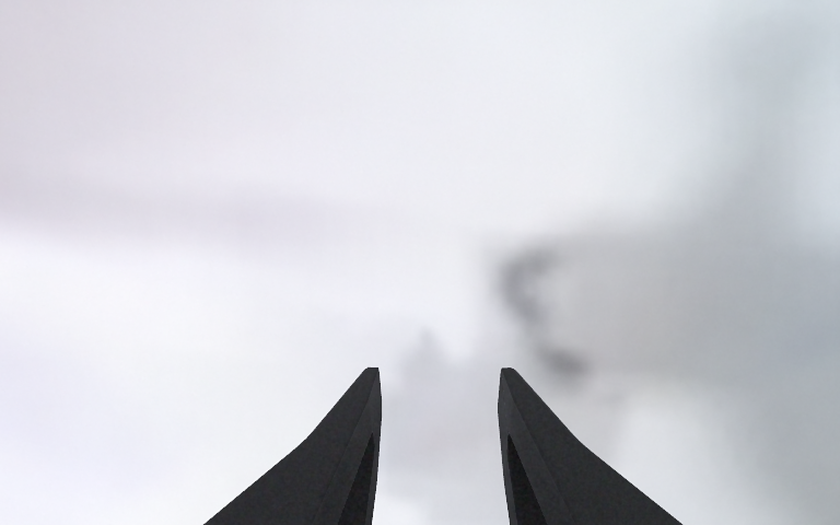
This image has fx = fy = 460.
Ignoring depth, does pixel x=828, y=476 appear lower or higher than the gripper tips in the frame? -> In the frame, pixel x=828, y=476 appears lower than the gripper tips.
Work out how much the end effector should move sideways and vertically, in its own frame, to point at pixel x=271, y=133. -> It's 5.7 cm to the left and 4.2 cm up in the gripper's frame.
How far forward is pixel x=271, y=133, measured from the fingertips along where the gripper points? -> Approximately 7.2 cm.
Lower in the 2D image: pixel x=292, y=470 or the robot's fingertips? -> In the 2D image, pixel x=292, y=470 appears lower than the robot's fingertips.
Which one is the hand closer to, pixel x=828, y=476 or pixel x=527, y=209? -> Pixel x=527, y=209, it's closer.
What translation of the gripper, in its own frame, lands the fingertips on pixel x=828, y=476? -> The hand-frame displacement from the fingertips to pixel x=828, y=476 is 18.4 cm to the right, 11.2 cm down and 6.0 cm forward.
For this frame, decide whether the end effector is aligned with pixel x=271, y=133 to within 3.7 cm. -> no
